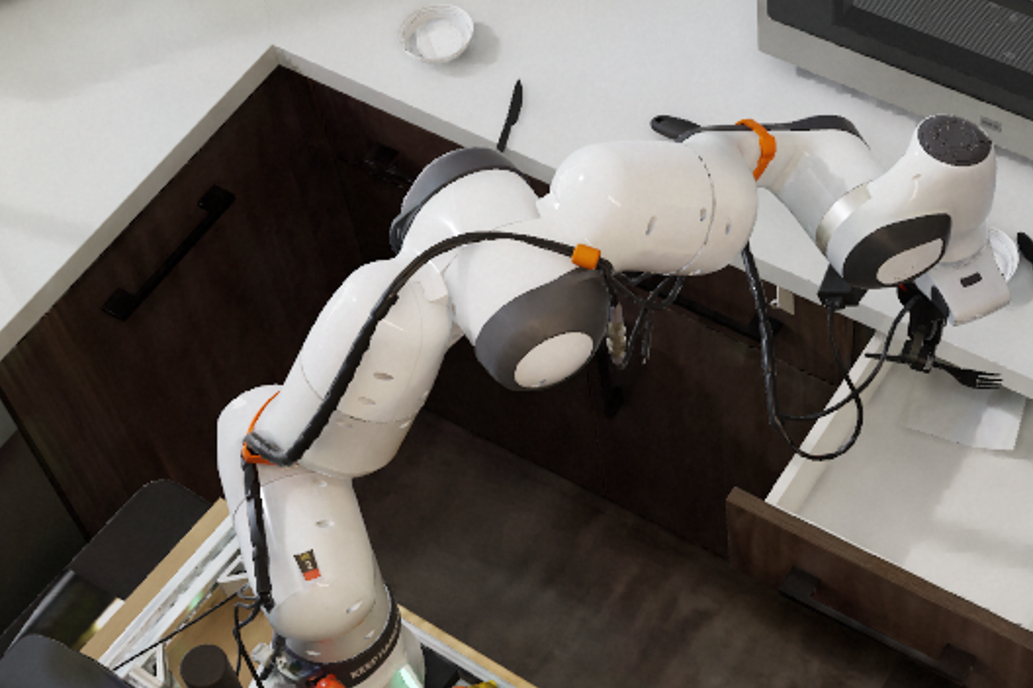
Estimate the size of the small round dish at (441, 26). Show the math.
Actual size ≈ 9.1 cm
Opposite edges: (397, 34), (471, 34)
Size in pixels = 471 − 397 = 74 px
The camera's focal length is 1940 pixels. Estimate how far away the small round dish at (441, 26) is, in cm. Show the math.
Depth = focal length × actual size ÷ size in pixels = 1940 × 9.1 ÷ 74 = 238.6 cm
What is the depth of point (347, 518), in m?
1.686
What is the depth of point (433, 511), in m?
3.029
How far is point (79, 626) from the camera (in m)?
2.116
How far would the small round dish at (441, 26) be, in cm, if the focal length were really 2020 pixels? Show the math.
Depth = focal length × actual size ÷ size in pixels = 2020 × 9.1 ÷ 74 = 248.4 cm
